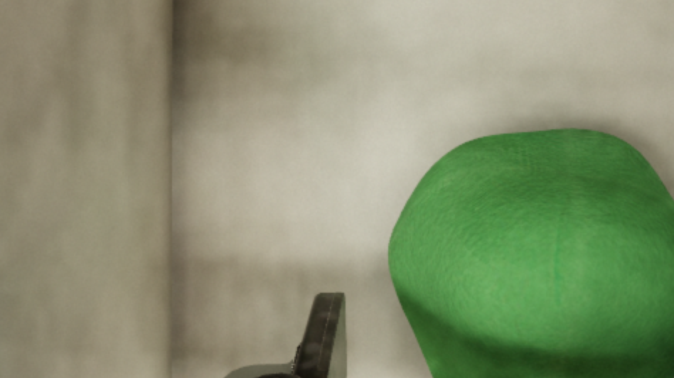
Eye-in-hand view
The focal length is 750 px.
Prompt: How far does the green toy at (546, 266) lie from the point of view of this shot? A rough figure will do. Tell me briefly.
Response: About 13 centimetres.

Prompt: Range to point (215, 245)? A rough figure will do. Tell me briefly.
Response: I'd say 20 centimetres.

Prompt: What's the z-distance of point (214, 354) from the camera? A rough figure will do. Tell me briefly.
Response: Close to 21 centimetres.

